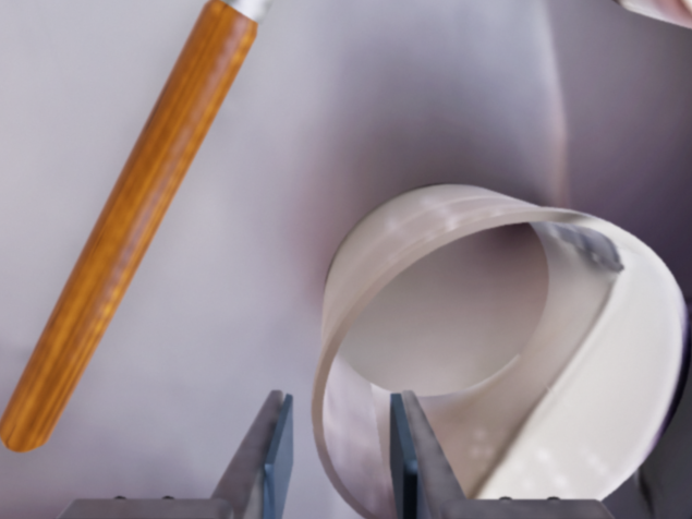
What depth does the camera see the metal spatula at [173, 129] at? around 0.202 meters
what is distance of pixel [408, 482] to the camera around 0.127 meters
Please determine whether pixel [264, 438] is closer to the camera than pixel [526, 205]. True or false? true
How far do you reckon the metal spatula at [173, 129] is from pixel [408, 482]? around 0.139 meters
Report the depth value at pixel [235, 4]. around 0.190 meters
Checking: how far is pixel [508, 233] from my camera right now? around 0.254 meters
